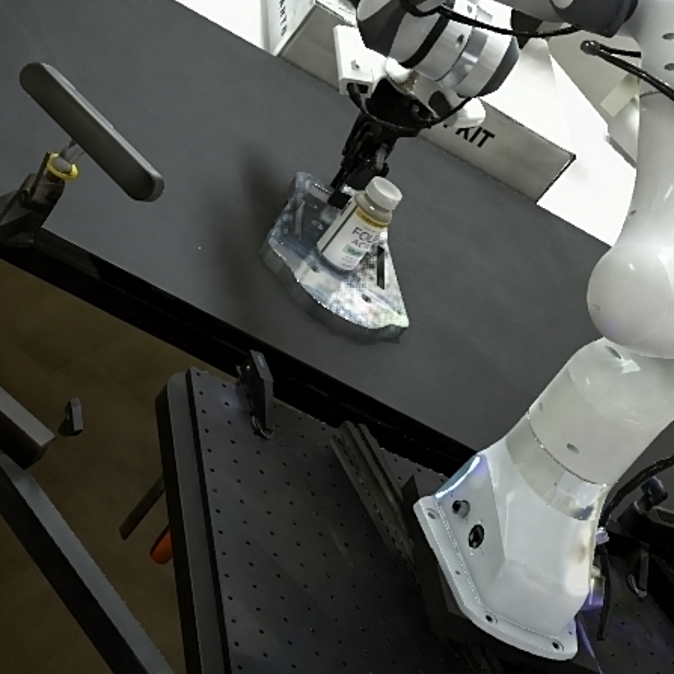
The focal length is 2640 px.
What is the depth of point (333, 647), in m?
2.42
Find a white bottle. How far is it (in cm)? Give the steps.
Pixel: (340, 248)
Opposite edges: (329, 263), (375, 203)
Size in pixels = √((375 - 329)² + (263 - 203)²) = 76 px
Real size ≈ 8.9 cm
Depth = focal length · real size / size in pixels = 2640 · 8.9 / 76 = 309.2 cm
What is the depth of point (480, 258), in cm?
328.4
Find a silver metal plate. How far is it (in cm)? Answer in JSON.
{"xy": [371, 284], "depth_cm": 299.8}
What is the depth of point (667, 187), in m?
2.45
